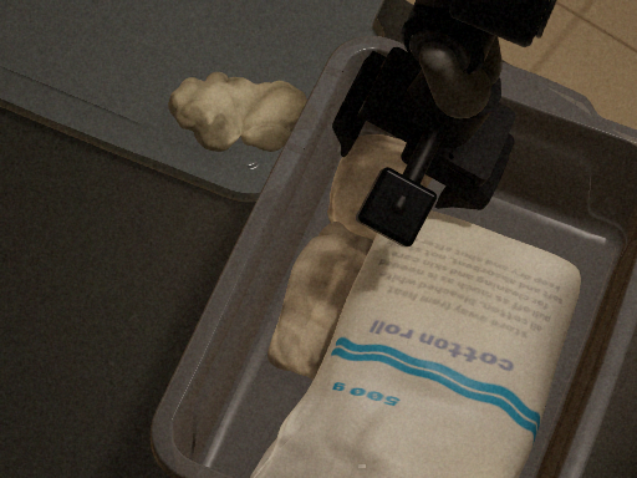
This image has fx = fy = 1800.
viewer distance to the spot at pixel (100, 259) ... 137 cm.
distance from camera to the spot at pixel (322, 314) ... 130 cm.
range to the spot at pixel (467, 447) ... 123 cm.
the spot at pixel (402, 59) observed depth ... 128 cm.
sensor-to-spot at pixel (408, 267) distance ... 129 cm.
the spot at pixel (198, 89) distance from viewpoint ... 141 cm.
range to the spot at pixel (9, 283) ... 135 cm.
